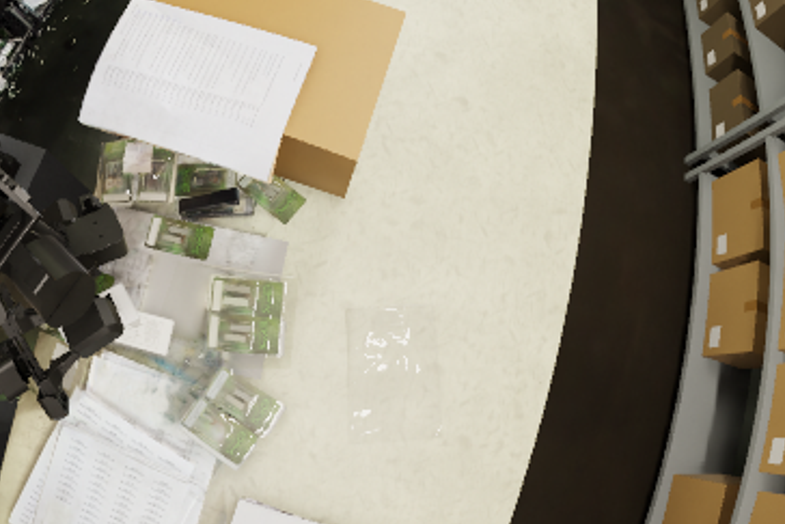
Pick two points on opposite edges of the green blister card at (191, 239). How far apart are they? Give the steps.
Real span ~ 8.6 cm
Endpoints: (157, 232), (211, 244)
Apparent span = sqrt((211 - 157)**2 + (244 - 232)**2) = 55 px
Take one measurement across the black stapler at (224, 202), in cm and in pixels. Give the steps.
Real span ~ 11.4 cm
Endpoints: (179, 206), (251, 200)
Apparent span = sqrt((251 - 179)**2 + (206 - 200)**2) = 72 px
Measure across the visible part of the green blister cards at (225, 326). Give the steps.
Real span ~ 14.1 cm
Endpoints: (222, 364), (232, 267)
Apparent span = sqrt((232 - 222)**2 + (364 - 267)**2) = 98 px
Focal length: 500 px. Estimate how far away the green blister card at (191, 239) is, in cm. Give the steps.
Distance = focal length * real span / apparent span = 500 * 8.6 / 55 = 78.2 cm
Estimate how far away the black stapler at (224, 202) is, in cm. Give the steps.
Distance = focal length * real span / apparent span = 500 * 11.4 / 72 = 79.2 cm
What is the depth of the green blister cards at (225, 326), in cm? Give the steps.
Distance = focal length * real span / apparent span = 500 * 14.1 / 98 = 71.9 cm
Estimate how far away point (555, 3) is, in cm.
96.5
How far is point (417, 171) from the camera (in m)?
0.82
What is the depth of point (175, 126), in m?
0.63
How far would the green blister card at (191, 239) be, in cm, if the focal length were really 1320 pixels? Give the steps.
Distance = focal length * real span / apparent span = 1320 * 8.6 / 55 = 206.4 cm
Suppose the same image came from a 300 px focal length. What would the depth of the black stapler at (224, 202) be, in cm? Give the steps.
Distance = focal length * real span / apparent span = 300 * 11.4 / 72 = 47.5 cm
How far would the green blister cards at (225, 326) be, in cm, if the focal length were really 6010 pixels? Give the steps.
Distance = focal length * real span / apparent span = 6010 * 14.1 / 98 = 864.7 cm
